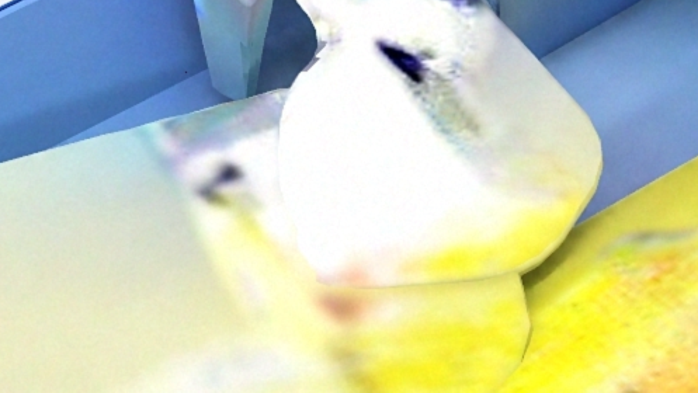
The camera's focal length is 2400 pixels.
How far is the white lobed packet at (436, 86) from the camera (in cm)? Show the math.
Actual size ≈ 13.6 cm
Opposite edges: (285, 97), (556, 78)
Apparent size = √((556 − 285)² + (97 − 78)²) = 272 px
Distance from the camera = focal length × actual size ÷ apparent size = 2400 × 13.6 ÷ 272 = 120.0 cm
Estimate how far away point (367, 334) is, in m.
1.12
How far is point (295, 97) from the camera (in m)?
1.20
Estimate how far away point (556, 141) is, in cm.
118.2
